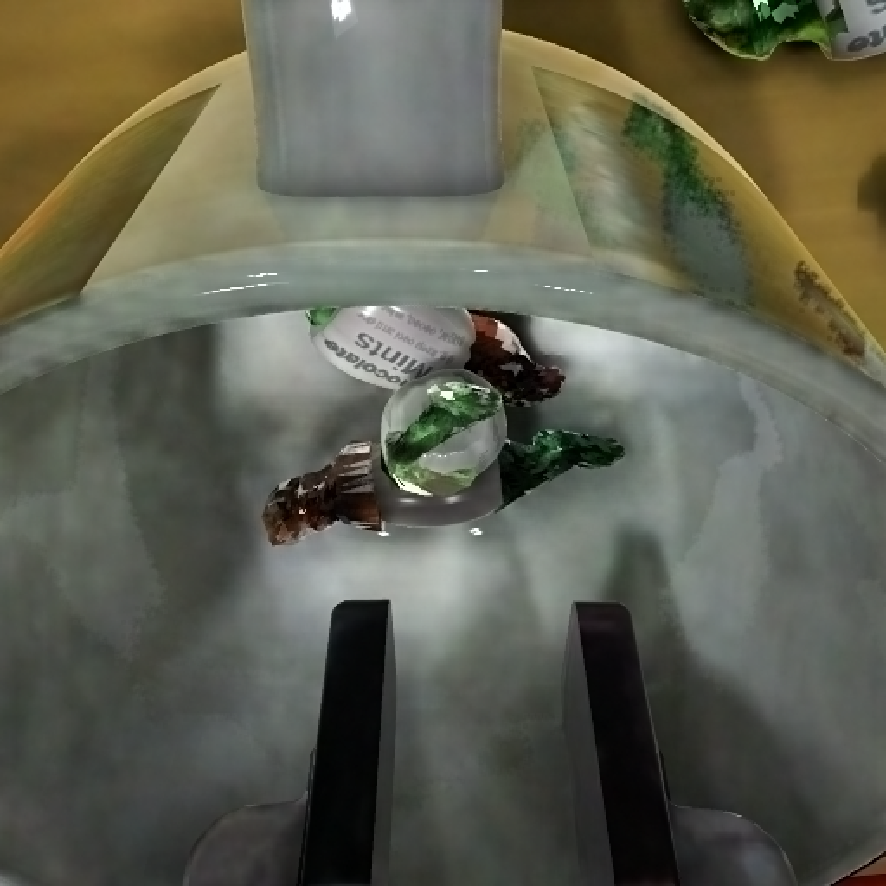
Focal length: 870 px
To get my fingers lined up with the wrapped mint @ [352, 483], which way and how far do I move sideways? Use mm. 20 mm left
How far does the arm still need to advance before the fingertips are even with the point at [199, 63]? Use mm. 63 mm
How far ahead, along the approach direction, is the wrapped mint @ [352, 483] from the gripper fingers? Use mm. 35 mm
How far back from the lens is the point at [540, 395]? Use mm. 152 mm
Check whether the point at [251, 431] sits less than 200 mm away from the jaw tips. yes
